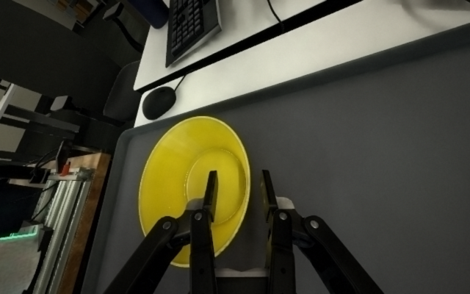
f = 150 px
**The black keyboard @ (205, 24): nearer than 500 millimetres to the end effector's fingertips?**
Yes

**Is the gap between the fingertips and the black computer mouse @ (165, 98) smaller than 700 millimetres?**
Yes

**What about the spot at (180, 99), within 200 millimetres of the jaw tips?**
No

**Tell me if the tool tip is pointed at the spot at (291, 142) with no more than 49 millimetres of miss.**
No

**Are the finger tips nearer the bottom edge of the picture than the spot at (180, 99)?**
Yes

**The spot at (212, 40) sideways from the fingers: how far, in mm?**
left by 54

